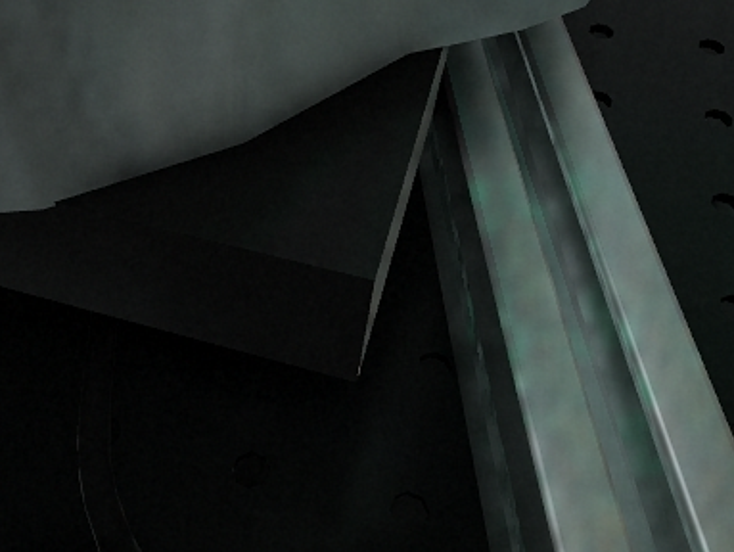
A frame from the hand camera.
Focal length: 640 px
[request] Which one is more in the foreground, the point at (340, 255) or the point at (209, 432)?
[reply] point at (340, 255)
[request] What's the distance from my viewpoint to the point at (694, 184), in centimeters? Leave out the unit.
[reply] 14.2
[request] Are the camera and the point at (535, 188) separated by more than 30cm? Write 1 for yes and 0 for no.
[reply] 0
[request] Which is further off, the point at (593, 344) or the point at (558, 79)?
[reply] point at (558, 79)
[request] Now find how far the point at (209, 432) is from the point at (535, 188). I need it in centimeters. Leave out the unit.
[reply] 6.7
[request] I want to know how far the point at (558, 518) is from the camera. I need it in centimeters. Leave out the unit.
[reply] 7.3
